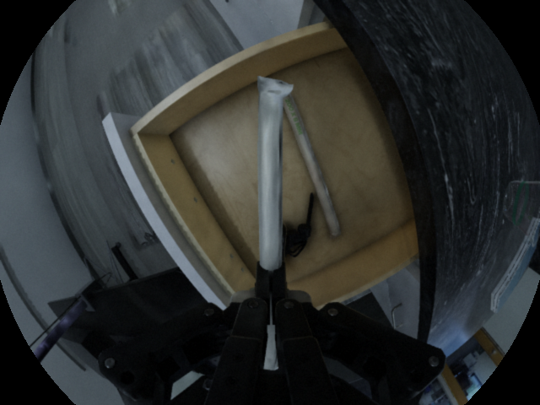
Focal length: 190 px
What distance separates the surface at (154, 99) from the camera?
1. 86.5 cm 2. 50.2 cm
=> 1
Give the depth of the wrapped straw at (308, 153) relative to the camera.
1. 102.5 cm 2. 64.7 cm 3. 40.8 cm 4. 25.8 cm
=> 4
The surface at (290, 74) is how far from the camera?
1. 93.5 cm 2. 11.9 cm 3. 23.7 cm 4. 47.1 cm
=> 3
